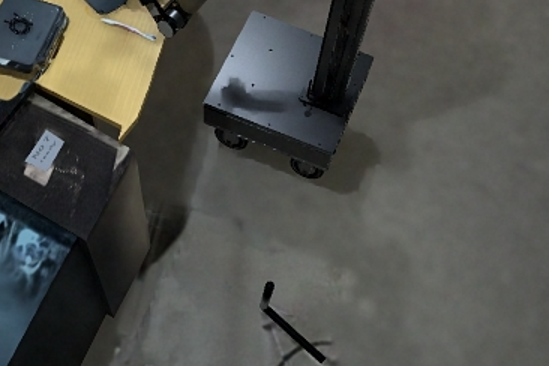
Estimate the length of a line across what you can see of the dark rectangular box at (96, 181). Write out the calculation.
Physical size ≈ 33.4 cm
Edges: (54, 223), (130, 149)
Size in the image = √((130 − 54)² + (223 − 149)²) = 106 px
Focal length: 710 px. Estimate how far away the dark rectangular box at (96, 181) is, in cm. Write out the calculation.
Distance = focal length × physical size / size in the image = 710 × 33.4 / 106 = 223.7 cm
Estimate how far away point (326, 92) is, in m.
2.751
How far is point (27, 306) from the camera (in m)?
2.035
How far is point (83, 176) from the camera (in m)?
2.195
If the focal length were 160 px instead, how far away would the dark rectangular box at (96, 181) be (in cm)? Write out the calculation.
Distance = focal length × physical size / size in the image = 160 × 33.4 / 106 = 50.4 cm
